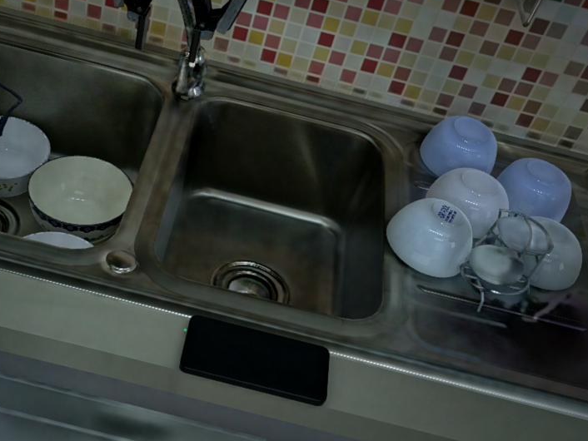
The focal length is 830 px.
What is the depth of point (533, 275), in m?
1.050
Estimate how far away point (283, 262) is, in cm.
126.1
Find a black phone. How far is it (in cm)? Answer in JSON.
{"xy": [260, 349], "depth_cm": 87.2}
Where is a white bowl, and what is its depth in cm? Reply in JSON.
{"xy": [434, 243], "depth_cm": 101.0}
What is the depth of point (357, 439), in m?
0.912
